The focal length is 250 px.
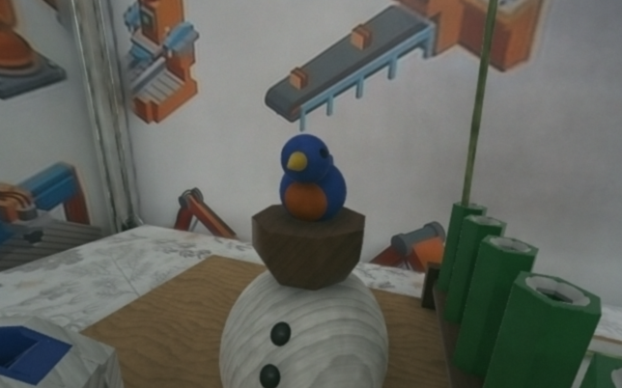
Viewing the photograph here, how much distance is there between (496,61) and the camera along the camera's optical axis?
0.238 meters

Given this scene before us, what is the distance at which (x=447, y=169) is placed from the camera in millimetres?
269

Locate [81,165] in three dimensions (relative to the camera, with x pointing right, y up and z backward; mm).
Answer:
(-328, 39, -393)

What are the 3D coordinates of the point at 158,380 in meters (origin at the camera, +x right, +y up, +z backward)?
(-0.084, -0.106, -0.142)

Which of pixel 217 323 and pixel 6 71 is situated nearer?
pixel 217 323

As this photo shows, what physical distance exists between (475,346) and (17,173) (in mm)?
495

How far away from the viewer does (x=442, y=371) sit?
0.142 m

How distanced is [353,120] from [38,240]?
437 mm

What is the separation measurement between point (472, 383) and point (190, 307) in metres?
0.197

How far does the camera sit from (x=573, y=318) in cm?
5.7

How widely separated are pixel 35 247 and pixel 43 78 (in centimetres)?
21.6

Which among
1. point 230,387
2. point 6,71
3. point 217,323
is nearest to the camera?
point 230,387

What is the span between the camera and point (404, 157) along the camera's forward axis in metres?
0.284

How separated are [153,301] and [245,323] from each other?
0.501 ft

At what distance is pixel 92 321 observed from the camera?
0.205m

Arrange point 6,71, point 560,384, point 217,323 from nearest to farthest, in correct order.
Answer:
point 560,384 < point 217,323 < point 6,71

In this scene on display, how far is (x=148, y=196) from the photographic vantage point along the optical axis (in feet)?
1.422

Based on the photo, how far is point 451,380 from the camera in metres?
0.113

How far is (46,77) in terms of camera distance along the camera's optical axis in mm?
354

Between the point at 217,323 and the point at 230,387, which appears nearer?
the point at 230,387

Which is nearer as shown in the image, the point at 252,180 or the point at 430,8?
the point at 430,8

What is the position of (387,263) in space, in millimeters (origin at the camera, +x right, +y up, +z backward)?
(104, -92, -313)

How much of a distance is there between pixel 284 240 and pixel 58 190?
0.434 metres
